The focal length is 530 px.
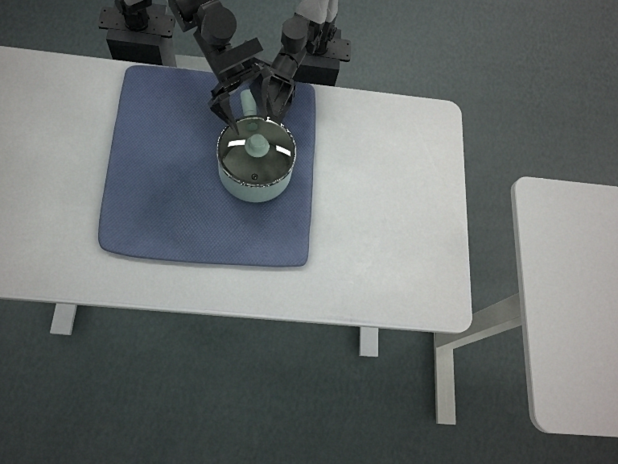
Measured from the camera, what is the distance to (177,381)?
1776 millimetres

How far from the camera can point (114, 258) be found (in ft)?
3.72

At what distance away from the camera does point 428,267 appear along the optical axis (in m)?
1.22

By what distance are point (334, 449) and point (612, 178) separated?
161.4 centimetres

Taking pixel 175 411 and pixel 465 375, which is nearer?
pixel 175 411

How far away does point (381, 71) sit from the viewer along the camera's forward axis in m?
2.30

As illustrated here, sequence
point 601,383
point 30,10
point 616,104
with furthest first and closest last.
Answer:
point 616,104
point 30,10
point 601,383

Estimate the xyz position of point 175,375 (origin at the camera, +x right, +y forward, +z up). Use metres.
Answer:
(-0.447, 1.781, -0.479)

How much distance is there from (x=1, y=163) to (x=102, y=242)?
29.9 centimetres

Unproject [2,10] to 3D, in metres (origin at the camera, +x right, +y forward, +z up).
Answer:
(-1.245, 2.167, 0.896)

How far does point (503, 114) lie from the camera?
230.8 centimetres

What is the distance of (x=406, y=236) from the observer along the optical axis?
1236 mm

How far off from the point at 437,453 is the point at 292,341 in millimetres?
613

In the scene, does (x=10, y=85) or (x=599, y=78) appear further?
(x=599, y=78)

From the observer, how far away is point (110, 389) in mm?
1741

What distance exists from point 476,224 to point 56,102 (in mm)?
1548

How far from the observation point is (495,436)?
1847mm
